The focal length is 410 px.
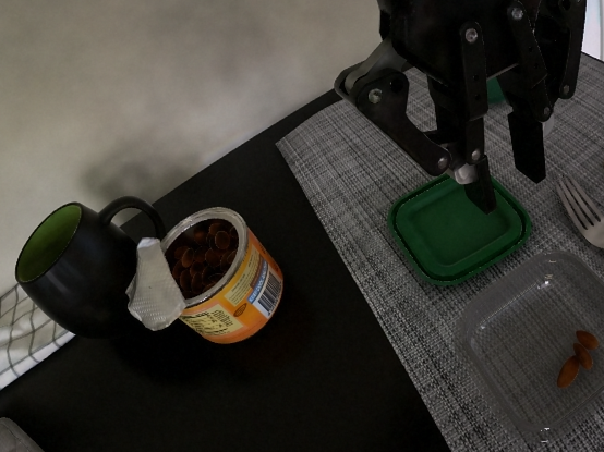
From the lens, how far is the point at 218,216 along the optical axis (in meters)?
0.296

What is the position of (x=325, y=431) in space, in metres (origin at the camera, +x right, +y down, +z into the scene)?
(0.016, 0.125, 0.224)

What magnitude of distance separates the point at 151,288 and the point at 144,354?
9.7 centimetres

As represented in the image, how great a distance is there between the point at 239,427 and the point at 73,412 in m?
0.182

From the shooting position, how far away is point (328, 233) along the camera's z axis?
0.323 meters

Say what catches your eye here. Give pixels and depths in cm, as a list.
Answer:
- black mug (87,300): 28.1 cm
- small clear lunchbox (552,302): 21.2 cm

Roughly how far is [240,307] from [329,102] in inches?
10.80

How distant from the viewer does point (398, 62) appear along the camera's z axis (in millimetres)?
151

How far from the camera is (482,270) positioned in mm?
249

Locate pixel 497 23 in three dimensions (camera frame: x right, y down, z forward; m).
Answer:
(0.084, -0.084, 0.143)

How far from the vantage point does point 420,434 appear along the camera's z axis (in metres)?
0.202

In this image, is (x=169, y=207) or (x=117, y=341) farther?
(x=169, y=207)

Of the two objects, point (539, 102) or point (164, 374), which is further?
point (164, 374)

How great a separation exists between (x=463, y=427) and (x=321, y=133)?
0.985 ft

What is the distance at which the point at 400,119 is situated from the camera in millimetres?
156

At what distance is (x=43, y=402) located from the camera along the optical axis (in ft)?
1.073

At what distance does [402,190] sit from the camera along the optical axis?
321mm

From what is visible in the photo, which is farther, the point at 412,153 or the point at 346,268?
the point at 346,268
